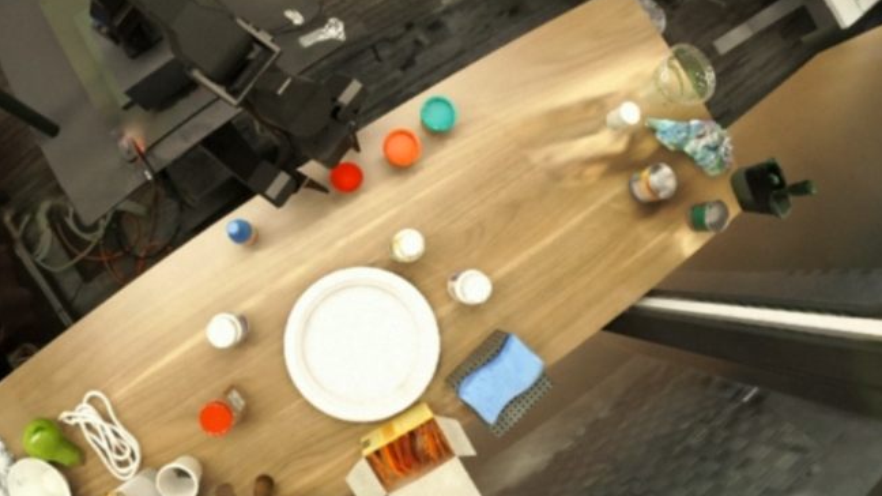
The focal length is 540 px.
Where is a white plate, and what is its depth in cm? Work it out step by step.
Pixel: (379, 345)
Endpoints: (284, 344), (439, 344)
Span in pixels = 439 - 284 = 155 px
Real span ≈ 21.8 cm
Depth = focal length × real span / span in pixels = 540 × 21.8 / 155 = 75.9 cm
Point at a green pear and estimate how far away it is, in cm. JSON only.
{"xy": [44, 440], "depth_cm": 69.6}
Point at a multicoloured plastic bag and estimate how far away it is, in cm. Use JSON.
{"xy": [700, 146], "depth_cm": 76.3}
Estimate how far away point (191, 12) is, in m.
0.469
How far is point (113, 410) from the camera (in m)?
0.756
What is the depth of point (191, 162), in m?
1.814
